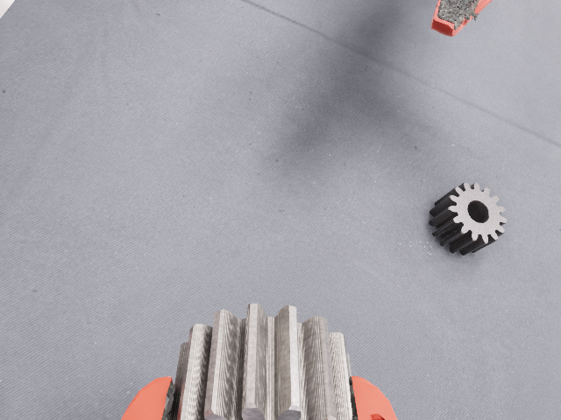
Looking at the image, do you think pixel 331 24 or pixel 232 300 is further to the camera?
pixel 331 24

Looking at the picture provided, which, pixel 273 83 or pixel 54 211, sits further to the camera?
pixel 273 83

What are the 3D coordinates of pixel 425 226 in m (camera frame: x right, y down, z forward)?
(0.096, 0.011, 0.358)

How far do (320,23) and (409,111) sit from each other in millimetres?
94

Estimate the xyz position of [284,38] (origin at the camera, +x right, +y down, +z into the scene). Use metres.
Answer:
(0.003, -0.124, 0.387)

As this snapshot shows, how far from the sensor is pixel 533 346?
34.5 cm

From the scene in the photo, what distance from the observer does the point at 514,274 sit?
362 millimetres

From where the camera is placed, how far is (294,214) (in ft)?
1.098

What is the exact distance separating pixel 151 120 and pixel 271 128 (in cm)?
7.7

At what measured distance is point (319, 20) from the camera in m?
0.403

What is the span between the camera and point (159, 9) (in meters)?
0.367

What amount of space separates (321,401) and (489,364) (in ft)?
0.848

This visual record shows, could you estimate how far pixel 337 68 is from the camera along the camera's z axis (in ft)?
1.278

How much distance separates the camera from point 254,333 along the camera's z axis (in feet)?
0.378

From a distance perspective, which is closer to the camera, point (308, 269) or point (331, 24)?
point (308, 269)

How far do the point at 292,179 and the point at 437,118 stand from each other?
13.0 cm

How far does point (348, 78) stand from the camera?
0.389 m
